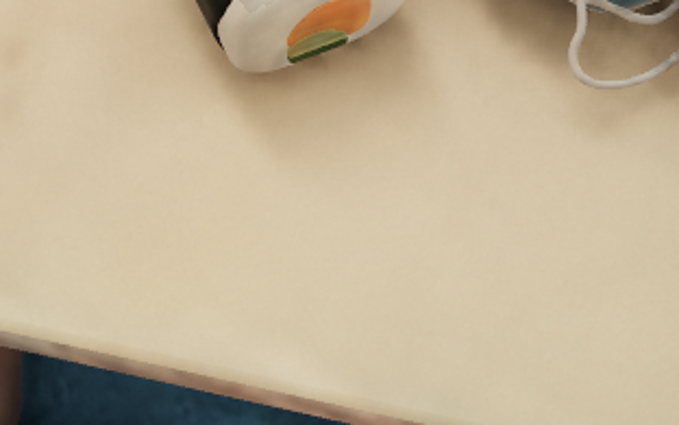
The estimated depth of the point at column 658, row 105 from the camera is 9.2 in.
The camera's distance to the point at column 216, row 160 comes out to 9.0 in.
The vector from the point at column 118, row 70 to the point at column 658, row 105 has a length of 3.6 in.
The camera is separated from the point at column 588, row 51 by 9.3 in.
